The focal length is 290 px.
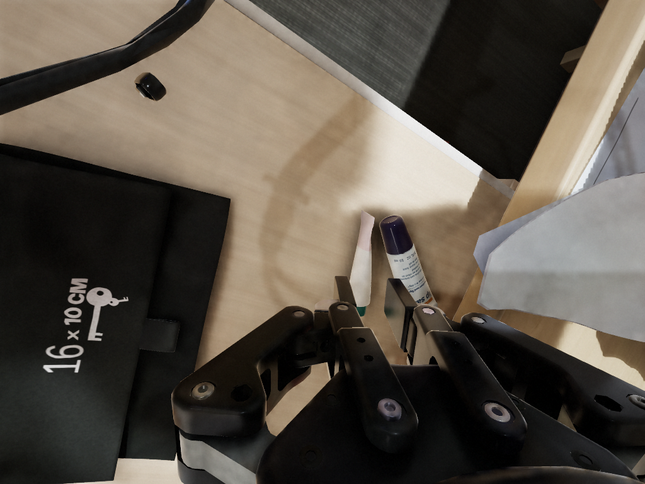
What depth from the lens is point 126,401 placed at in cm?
16.6

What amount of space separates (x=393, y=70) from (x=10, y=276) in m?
0.980

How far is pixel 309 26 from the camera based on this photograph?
788mm

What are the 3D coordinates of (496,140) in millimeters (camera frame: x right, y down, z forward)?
(614, -357, 1037)

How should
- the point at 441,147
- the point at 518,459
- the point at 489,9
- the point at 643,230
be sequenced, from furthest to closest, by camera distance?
the point at 489,9 → the point at 441,147 → the point at 643,230 → the point at 518,459

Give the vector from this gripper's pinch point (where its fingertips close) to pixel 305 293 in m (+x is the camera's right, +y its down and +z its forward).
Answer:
(-0.036, 0.004, 0.024)

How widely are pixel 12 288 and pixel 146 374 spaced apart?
77 millimetres

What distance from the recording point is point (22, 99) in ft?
0.235

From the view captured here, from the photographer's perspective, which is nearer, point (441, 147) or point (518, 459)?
point (518, 459)

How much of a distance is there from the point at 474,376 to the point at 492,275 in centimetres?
5.6

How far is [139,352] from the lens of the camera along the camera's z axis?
166mm

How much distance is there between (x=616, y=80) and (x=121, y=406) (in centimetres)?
30.4

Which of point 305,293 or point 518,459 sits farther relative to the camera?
point 305,293

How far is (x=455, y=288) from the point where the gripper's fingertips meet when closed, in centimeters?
10.0

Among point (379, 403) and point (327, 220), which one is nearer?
point (379, 403)

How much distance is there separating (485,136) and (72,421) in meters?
1.204

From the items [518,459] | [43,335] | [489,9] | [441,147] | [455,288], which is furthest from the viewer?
[489,9]

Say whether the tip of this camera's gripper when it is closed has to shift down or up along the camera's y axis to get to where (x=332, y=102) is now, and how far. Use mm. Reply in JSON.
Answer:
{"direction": "up", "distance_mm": 112}

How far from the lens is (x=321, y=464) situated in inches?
2.41

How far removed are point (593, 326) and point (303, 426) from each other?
0.125m

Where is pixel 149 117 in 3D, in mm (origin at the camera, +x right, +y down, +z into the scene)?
(-87, -63, 148)

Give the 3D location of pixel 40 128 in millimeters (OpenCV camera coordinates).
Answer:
(-131, -53, 137)

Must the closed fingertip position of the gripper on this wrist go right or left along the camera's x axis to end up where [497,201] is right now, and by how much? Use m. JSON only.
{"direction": "right", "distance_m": 0.108}

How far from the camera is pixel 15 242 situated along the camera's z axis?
12.8 cm

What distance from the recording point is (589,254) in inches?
4.52

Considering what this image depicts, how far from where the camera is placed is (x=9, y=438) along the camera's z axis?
0.471 ft

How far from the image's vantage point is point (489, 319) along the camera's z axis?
0.394 ft
